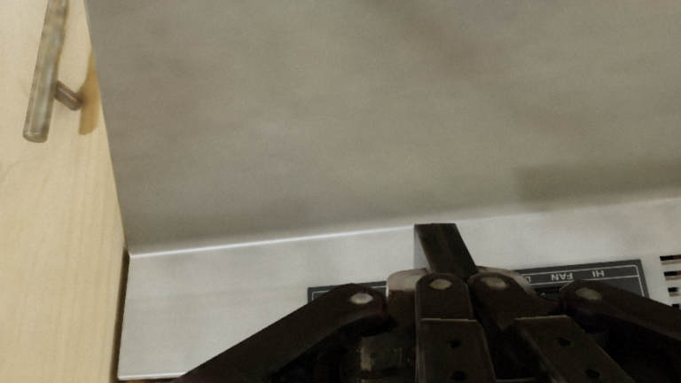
Estimate the distance that separates the spot at <105, 33> and the spot at <412, 147>. Use cm.
12.3 centimeters
Range to the spot at <32, 20>? Use cm.
37.6 centimeters
Between the spot at <663, 22> and the spot at <336, 355>, what's closest to the camera?
the spot at <336, 355>
